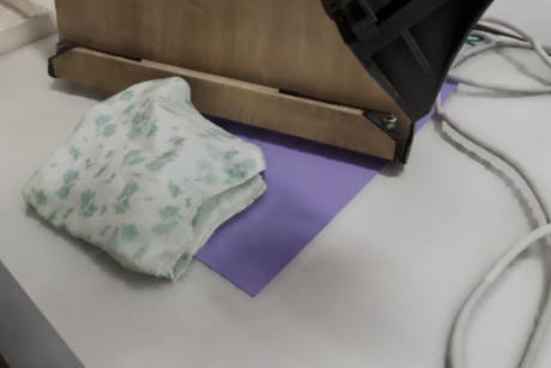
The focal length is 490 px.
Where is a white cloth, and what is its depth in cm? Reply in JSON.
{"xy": [147, 175], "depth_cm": 37.1}
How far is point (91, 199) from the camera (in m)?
0.380
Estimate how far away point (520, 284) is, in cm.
35.3
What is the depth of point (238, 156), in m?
0.424
